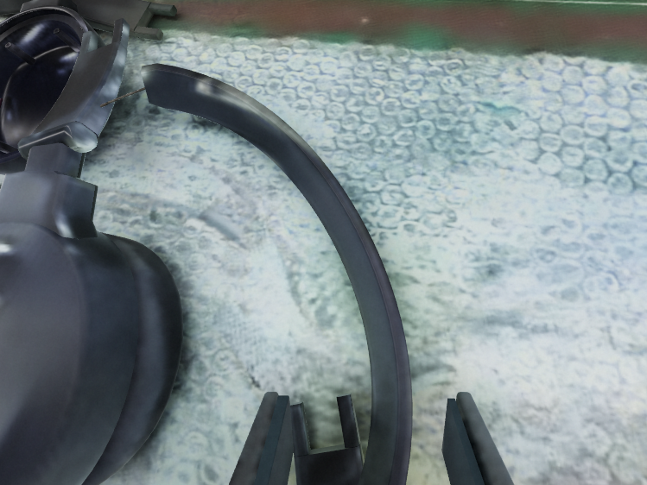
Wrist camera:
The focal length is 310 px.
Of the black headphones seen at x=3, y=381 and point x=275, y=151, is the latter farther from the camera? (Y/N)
Y
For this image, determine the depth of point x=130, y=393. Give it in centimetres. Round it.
Depth: 13 centimetres.
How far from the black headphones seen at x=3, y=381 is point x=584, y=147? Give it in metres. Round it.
Approximately 0.23 metres.
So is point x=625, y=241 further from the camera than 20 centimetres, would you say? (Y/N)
N
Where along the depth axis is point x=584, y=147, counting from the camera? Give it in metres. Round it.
Roughly 0.13 metres from the viewpoint.
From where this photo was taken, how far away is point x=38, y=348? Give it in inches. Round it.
Point x=38, y=348 sits about 4 inches away.
